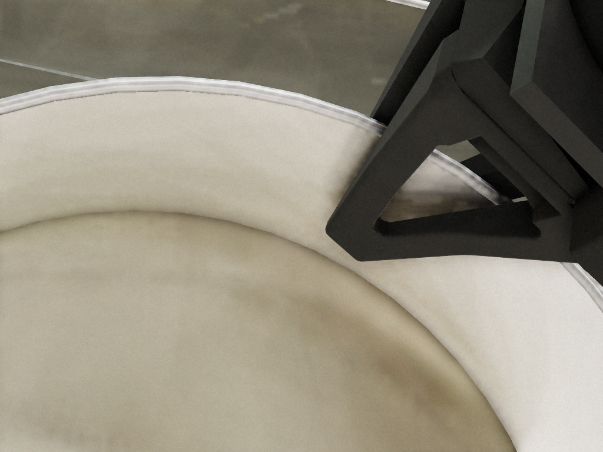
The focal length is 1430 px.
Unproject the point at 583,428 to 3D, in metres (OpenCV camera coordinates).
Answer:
(0.079, 0.057, 0.401)

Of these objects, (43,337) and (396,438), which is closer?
(43,337)

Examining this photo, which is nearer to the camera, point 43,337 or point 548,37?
point 548,37

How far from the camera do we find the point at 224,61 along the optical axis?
456 mm

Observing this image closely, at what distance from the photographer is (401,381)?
412 mm

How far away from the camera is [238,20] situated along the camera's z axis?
0.433 meters

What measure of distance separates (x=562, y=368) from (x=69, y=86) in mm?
158

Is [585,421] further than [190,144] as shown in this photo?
Yes

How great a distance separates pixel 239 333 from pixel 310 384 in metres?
0.025

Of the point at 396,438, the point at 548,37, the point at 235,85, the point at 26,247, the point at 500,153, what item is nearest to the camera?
the point at 548,37

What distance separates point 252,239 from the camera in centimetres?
40.5

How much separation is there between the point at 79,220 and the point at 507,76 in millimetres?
130

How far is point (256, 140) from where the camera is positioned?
0.374 m

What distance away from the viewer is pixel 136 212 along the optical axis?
15.54 inches

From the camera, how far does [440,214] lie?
38.0 centimetres

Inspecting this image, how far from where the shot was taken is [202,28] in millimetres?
437

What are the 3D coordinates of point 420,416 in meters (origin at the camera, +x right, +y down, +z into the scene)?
(0.034, 0.055, 0.411)

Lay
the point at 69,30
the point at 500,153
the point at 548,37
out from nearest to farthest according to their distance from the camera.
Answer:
the point at 548,37, the point at 500,153, the point at 69,30

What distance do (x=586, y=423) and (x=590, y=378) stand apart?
0.049 ft

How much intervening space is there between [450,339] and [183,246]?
83 millimetres

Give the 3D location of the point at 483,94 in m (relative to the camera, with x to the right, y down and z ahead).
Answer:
(0.041, -0.030, 0.324)

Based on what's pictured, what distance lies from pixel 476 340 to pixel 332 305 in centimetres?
4.3

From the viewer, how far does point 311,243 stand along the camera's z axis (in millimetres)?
409
